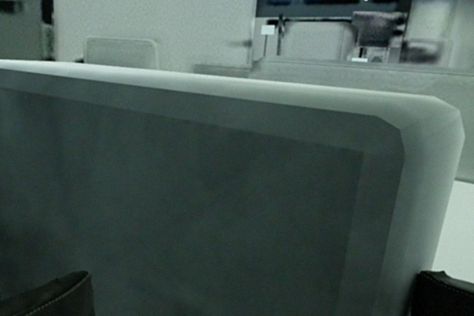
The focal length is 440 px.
How far must the end effector travel sideways and vertically to aim directly at pixel [92, 184]?
[a] left 4.2 cm / up 1.4 cm [b] right 4.2 cm / up 1.4 cm
a
Measured only along the gripper's pointing direction, how far away from the fingertips is pixel [92, 184]?
[a] 1.8 cm [b] 3.6 cm [c] 0.9 cm
b
